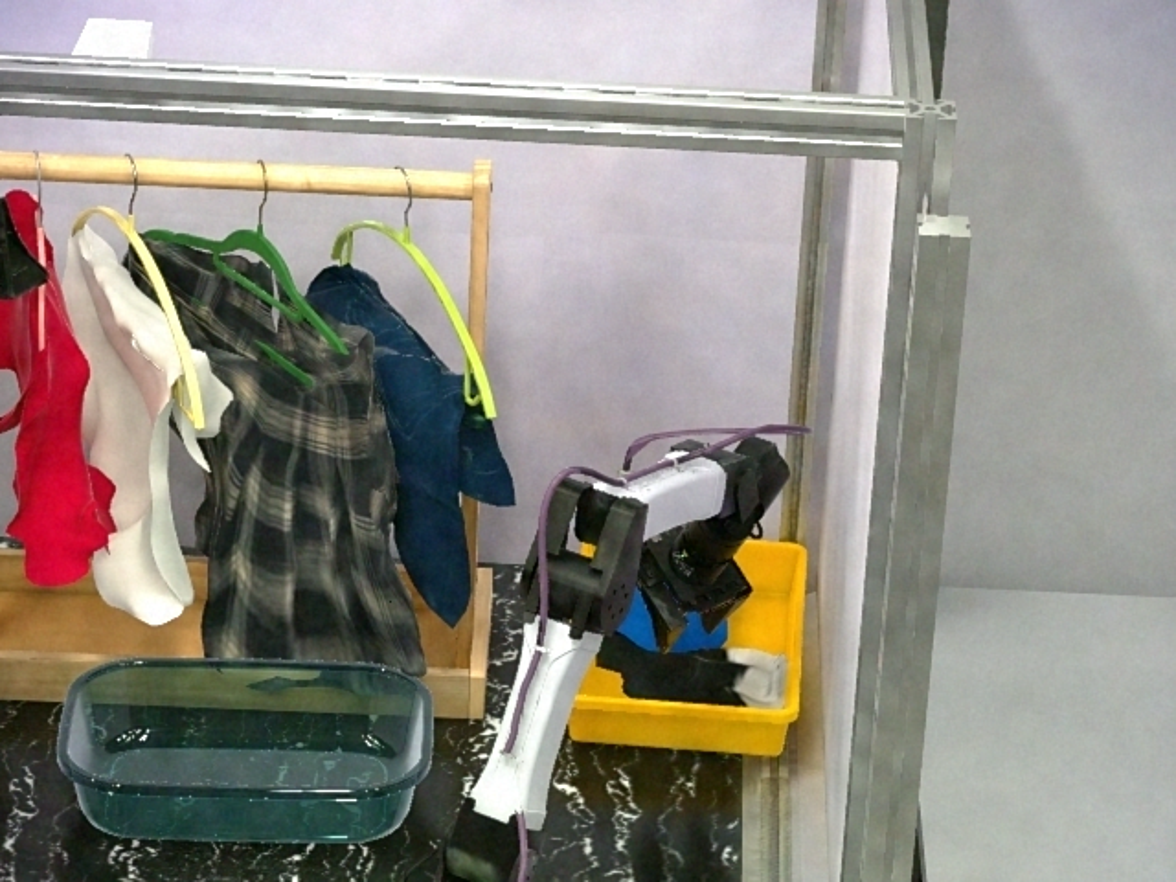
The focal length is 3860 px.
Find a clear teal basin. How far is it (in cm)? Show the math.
Position in the image: (361, 739)
Endpoints: (57, 745), (431, 754)
Size in the image = sqrt((431 - 57)**2 + (754 - 745)**2) = 374 px
Real size ~ 37.3 cm
Depth = focal length * real size / size in the image = 3860 * 37.3 / 374 = 385.0 cm
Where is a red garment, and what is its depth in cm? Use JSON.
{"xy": [68, 524], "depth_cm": 386.5}
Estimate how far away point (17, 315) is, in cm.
393.8
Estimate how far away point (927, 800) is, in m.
4.00
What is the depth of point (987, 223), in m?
4.21
